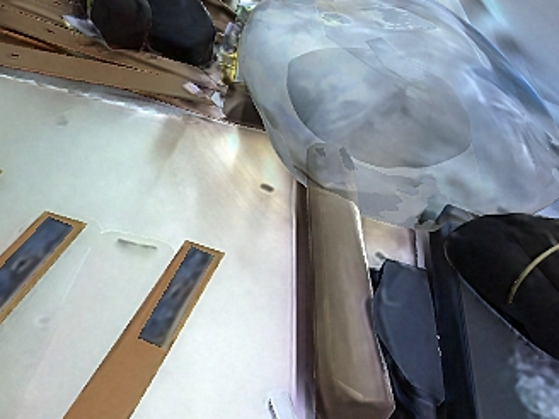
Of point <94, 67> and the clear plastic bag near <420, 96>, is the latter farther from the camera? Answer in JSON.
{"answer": false}
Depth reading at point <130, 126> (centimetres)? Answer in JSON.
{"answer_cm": 29.4}
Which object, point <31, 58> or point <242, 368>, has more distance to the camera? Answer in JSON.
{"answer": "point <31, 58>"}
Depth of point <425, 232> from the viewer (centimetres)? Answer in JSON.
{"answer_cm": 31.2}
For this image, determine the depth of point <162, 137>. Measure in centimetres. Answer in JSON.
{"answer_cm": 29.7}
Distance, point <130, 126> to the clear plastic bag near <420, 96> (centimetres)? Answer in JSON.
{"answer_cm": 14.5}
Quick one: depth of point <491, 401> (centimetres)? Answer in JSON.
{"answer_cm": 20.2}
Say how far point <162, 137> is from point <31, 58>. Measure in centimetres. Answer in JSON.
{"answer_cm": 7.7}
